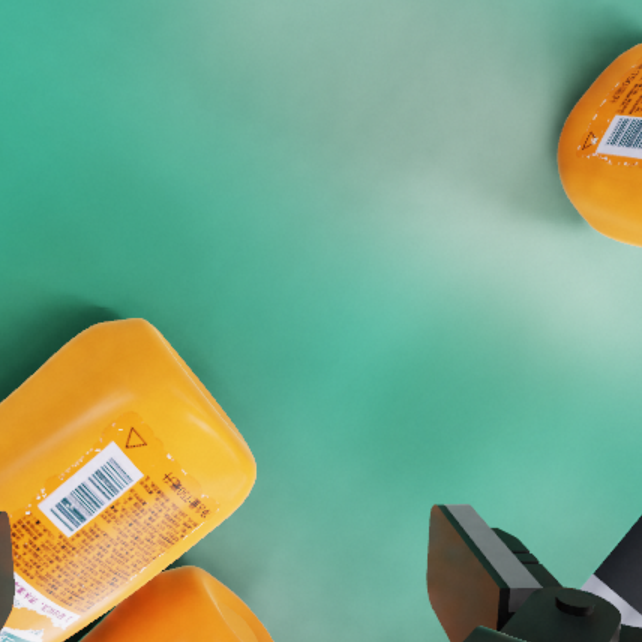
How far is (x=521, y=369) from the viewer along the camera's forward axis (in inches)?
15.32

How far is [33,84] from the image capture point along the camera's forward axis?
239 mm

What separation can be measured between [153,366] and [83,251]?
64mm

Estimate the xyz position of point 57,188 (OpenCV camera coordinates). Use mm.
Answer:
(-95, -47, 254)

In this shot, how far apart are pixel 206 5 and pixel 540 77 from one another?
0.497 ft

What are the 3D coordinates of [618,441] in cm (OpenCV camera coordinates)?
(17.7, 7.4, 44.7)

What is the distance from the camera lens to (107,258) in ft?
0.886

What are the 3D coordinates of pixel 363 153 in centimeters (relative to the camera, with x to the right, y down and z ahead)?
(1.6, -6.7, 30.4)

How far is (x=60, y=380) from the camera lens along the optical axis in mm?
236

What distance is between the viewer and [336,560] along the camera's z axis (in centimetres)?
38.1

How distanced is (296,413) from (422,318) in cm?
7.5

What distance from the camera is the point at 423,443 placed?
1.240ft

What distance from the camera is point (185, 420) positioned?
22.8 cm

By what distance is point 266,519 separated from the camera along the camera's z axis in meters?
0.350

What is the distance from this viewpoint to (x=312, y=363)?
1.080 ft

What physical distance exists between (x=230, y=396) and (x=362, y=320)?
0.230 feet
